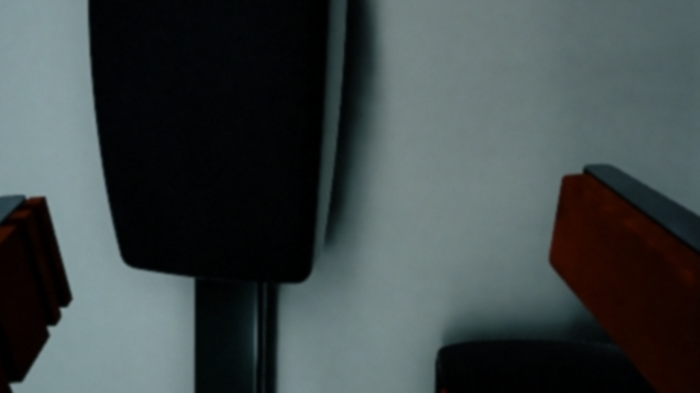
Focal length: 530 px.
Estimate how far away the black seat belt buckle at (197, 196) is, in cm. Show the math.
Real span ≈ 4.8 cm
Opposite edges: (106, 196), (330, 196)
Apparent span = 330 - 106 = 224 px
Distance from the camera = focal length * real span / apparent span = 530 * 4.8 / 224 = 11.4 cm
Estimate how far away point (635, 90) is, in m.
0.12
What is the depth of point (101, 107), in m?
0.11
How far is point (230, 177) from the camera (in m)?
0.11
